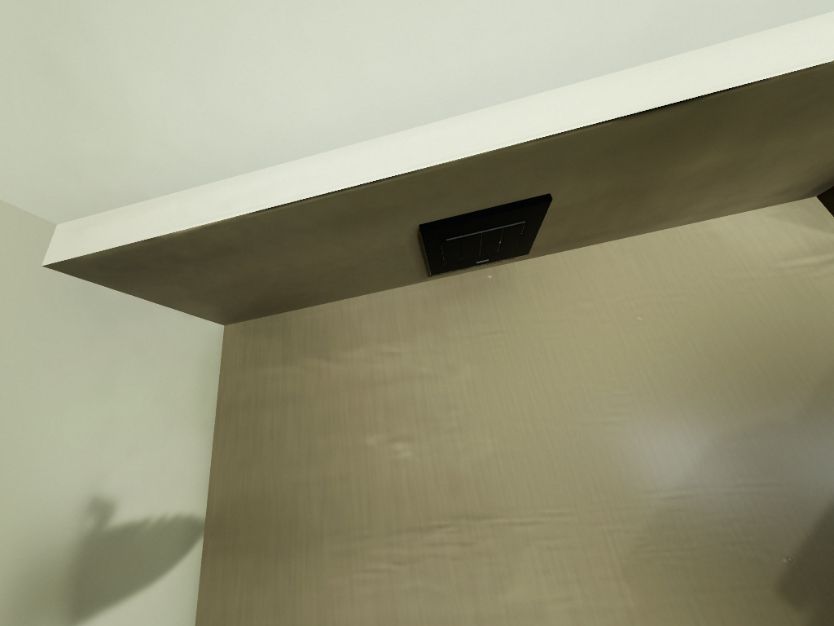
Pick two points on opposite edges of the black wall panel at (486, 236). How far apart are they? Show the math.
Actual size ≈ 12.0 cm
Edges: (425, 251), (542, 223)
Apparent size = √((542 − 425)² + (251 − 223)²) = 120 px
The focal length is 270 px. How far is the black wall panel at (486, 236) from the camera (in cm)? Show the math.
Distance from the camera = focal length × actual size / apparent size = 270 × 12.0 / 120 = 27.0 cm
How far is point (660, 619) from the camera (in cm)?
22.8
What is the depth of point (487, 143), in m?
0.19
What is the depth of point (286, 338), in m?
0.37
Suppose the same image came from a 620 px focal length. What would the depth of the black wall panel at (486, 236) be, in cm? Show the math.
Distance from the camera = focal length × actual size / apparent size = 620 × 12.0 / 120 = 62.0 cm
